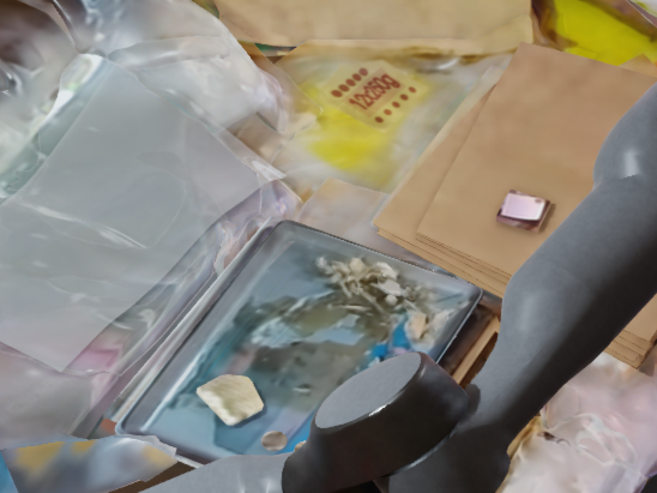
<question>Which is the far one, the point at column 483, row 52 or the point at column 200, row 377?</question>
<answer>The point at column 483, row 52.</answer>
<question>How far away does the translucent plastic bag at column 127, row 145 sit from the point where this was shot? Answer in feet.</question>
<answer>About 9.5 ft.</answer>
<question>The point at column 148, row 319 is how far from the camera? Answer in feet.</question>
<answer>About 8.9 ft.</answer>
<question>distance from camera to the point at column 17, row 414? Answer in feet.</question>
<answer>About 8.6 ft.</answer>
